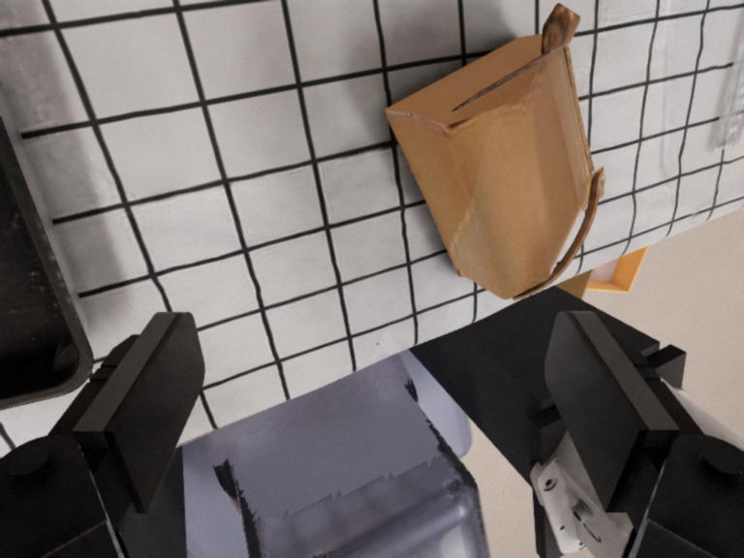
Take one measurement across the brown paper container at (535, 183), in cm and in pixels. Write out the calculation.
Real size ≈ 12.2 cm
Opposite edges: (479, 58), (571, 262)
Size in pixels = √((571 − 479)² + (262 − 58)²) = 224 px
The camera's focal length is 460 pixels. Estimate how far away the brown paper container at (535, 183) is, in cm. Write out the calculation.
Distance = focal length × real size ÷ size in pixels = 460 × 12.2 ÷ 224 = 25.1 cm
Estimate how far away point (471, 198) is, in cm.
22.7
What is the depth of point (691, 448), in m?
0.071
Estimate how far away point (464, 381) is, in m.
0.564
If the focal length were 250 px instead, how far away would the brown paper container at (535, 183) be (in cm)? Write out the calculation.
Distance = focal length × real size ÷ size in pixels = 250 × 12.2 ÷ 224 = 13.6 cm
